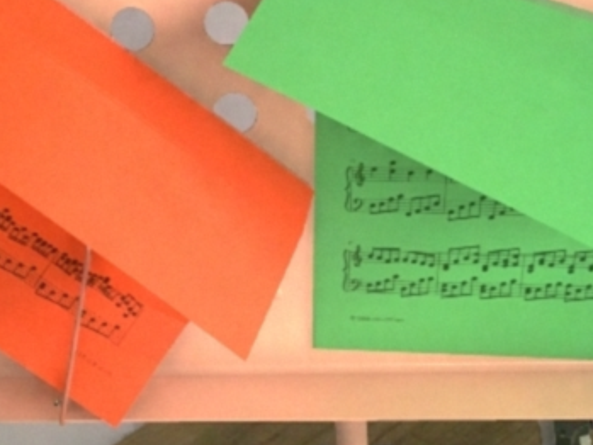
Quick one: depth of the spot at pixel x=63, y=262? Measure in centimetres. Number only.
58.8

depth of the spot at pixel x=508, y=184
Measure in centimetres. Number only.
46.1

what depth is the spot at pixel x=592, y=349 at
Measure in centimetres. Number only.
60.0

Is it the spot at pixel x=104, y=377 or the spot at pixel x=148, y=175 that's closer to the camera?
spot at pixel x=148, y=175

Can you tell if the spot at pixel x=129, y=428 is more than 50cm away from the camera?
yep

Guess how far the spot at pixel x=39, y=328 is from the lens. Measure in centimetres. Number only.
58.9

